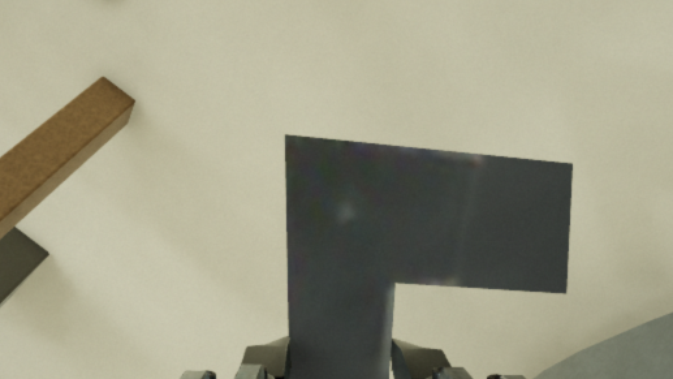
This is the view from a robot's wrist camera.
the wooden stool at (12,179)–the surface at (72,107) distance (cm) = 8
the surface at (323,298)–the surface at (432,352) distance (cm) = 4
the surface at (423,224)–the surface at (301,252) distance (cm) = 4
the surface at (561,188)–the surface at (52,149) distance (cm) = 39
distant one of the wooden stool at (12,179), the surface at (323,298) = wooden stool at (12,179)
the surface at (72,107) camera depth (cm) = 50
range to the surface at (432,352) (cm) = 19
